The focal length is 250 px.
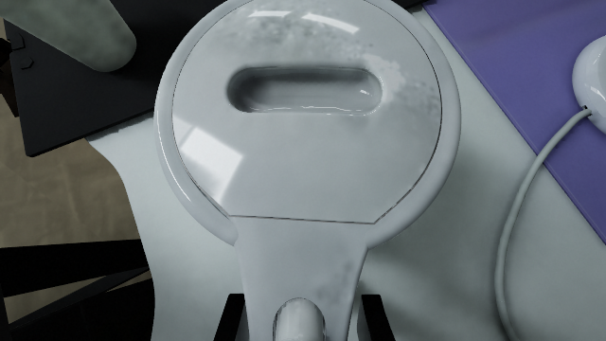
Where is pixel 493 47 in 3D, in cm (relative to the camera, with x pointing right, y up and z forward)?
(21.0, 13.5, 27.6)

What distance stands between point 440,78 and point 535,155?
0.235 meters

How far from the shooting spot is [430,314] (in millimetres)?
221

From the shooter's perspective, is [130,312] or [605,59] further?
[130,312]

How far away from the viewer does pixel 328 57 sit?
0.095 metres

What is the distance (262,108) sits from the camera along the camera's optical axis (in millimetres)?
105

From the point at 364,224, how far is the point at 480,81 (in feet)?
0.898

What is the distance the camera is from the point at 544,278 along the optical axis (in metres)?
0.225

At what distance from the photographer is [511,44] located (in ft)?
0.907

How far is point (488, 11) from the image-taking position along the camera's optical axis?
0.942ft

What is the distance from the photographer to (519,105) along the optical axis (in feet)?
0.854

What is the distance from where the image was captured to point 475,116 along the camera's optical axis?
26.2 centimetres

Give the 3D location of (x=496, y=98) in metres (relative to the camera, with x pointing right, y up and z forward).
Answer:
(0.203, 0.076, 0.263)

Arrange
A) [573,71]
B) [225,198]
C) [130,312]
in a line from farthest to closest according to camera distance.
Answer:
[130,312]
[573,71]
[225,198]

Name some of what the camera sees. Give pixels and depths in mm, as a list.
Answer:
- kettle cable (531, 170): 240 mm
- white electric kettle (350, 166): 88 mm

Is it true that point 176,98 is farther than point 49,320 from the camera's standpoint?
No

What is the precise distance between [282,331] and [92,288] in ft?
3.520

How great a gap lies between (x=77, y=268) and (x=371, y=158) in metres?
0.628
